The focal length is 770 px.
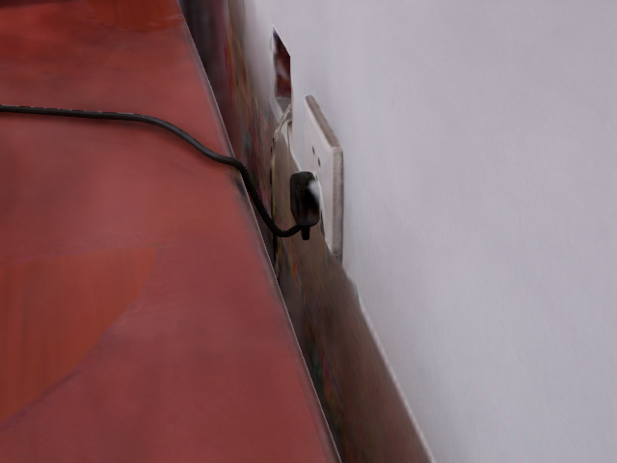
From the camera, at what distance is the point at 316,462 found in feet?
1.050

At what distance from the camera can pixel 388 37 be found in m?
0.382

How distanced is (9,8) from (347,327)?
1.617 ft

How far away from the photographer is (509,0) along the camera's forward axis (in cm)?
25.6

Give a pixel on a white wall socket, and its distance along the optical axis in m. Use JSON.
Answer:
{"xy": [324, 189], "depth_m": 0.540}

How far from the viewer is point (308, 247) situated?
673mm

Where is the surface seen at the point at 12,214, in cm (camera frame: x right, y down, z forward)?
(-18.4, -1.0, 47.8)

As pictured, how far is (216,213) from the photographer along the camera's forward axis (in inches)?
18.49

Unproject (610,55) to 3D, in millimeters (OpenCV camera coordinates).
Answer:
(81, -47, 206)

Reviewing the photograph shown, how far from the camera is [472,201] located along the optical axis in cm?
30.9

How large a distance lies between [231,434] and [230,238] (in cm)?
14.2

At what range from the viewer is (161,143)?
0.543 metres

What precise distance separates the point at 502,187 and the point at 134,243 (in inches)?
9.50

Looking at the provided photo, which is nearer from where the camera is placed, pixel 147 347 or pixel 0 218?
pixel 147 347

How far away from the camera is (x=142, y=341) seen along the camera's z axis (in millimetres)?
382

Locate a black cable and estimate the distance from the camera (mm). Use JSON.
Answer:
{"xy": [17, 109], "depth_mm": 586}

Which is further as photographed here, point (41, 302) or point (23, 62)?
point (23, 62)

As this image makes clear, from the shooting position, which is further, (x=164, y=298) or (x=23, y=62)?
(x=23, y=62)

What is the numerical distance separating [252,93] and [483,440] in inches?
23.78
